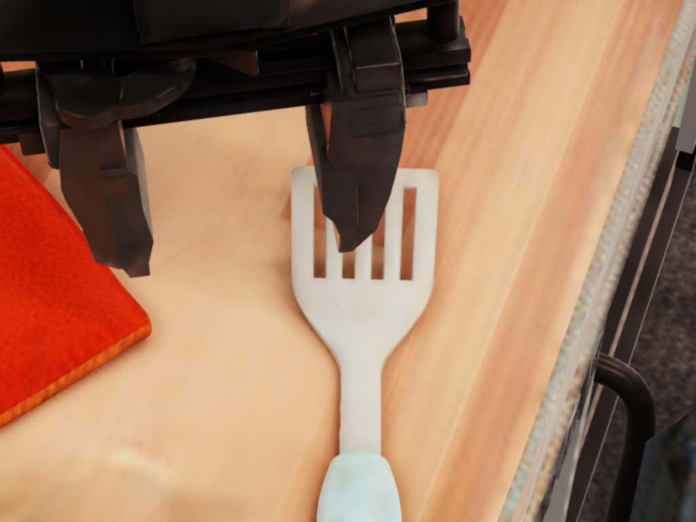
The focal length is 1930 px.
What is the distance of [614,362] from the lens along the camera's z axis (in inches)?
29.30

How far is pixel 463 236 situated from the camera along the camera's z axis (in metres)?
0.466

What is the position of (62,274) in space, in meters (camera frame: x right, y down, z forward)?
(-0.065, 0.003, 0.440)

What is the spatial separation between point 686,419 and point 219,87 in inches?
6.01

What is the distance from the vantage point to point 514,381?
0.439m

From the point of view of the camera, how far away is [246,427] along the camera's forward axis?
0.429 metres

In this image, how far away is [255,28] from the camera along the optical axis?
352 millimetres

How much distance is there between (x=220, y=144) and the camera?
1.588 feet

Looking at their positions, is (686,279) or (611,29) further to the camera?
(686,279)

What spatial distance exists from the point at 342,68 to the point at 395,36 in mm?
13

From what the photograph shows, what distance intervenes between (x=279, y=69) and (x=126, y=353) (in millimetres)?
99

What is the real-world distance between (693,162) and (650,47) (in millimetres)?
668

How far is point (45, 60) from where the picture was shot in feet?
1.161

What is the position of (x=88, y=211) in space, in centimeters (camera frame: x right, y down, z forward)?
(-5.1, -1.0, 38.1)

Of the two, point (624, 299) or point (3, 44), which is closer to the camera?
point (3, 44)

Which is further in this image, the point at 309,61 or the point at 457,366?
the point at 457,366

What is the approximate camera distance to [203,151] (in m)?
0.482

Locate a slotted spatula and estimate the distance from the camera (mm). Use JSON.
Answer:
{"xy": [338, 316], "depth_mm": 445}
